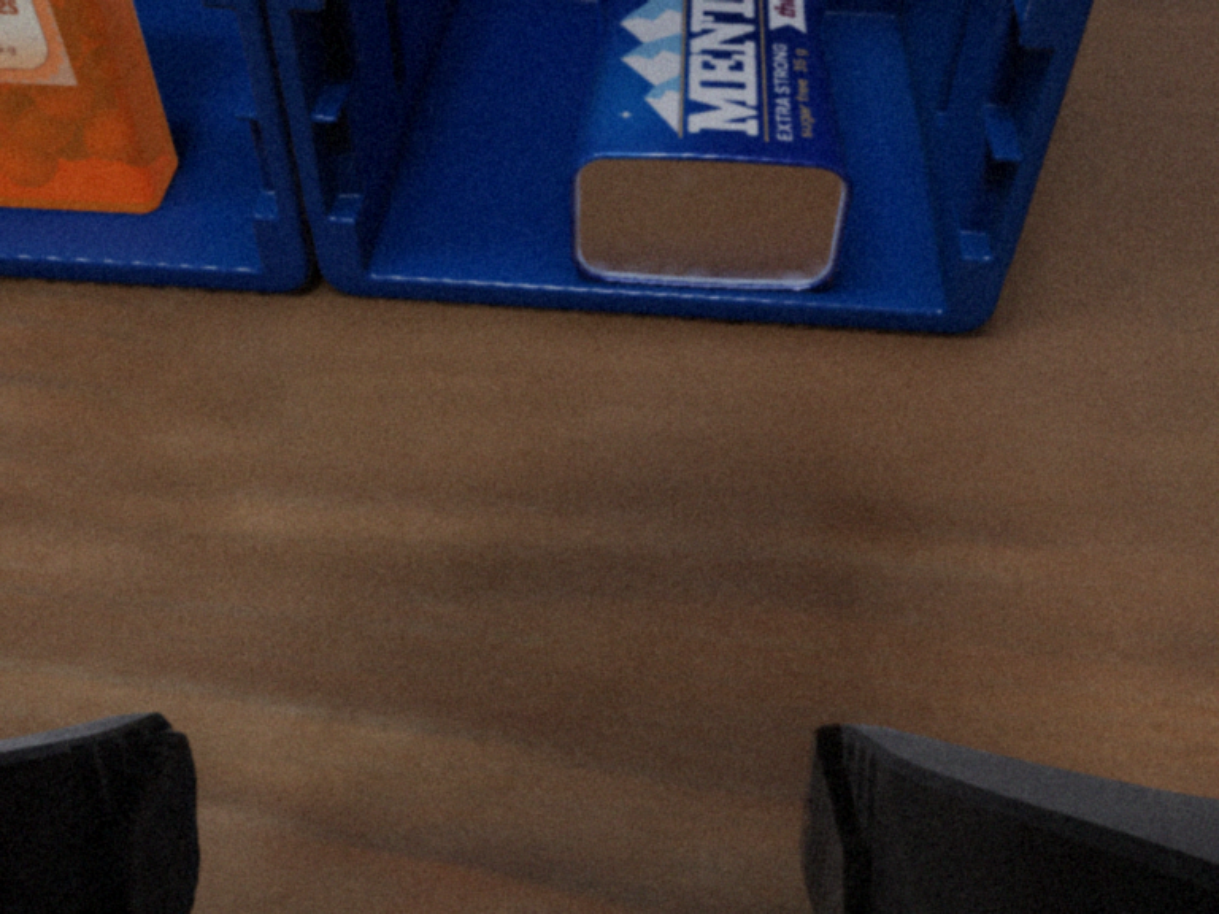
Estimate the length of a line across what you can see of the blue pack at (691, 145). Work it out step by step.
Real span ≈ 3.7 cm
Opposite edges: (574, 145), (845, 145)
Span in the image = 845 - 574 = 271 px
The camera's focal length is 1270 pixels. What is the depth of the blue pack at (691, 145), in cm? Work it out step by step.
Depth = focal length * real span / span in the image = 1270 * 3.7 / 271 = 17.3 cm
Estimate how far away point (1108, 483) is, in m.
0.170
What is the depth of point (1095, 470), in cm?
17.1
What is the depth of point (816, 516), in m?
0.165
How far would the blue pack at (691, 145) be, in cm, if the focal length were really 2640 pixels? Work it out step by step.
Depth = focal length * real span / span in the image = 2640 * 3.7 / 271 = 36.0 cm
